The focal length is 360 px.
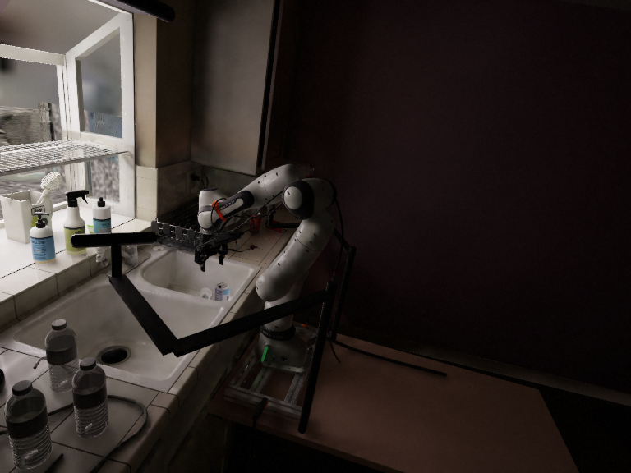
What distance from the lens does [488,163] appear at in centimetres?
229.4

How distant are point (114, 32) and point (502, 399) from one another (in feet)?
7.244

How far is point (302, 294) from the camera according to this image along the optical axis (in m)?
2.843

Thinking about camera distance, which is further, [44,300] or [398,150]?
[398,150]

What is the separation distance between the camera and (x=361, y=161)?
7.955ft

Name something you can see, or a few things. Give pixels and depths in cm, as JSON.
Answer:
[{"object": "water bottle", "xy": [63, 375], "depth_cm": 88.5}, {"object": "spray bottle", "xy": [75, 222], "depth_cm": 131.9}, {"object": "white dish brush", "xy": [56, 180], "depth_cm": 138.8}, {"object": "blue pump bottle", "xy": [40, 254], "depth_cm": 125.1}]

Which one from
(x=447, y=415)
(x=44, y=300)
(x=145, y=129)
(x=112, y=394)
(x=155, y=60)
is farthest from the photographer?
(x=145, y=129)

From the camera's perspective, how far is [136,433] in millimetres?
830

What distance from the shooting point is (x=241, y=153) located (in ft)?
6.275

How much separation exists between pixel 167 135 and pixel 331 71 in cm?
113.6

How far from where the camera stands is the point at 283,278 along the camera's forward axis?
46.74 inches

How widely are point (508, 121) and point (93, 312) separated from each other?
2.409 metres

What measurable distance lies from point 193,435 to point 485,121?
7.371 ft

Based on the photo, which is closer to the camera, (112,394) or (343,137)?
(112,394)

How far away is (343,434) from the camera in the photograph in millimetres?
1157

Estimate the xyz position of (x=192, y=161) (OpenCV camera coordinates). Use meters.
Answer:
(-0.678, -0.415, 1.976)

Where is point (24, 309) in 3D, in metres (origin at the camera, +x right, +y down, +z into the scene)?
(-0.924, 0.231, 1.134)

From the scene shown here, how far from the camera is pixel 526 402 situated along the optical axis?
143.6 centimetres
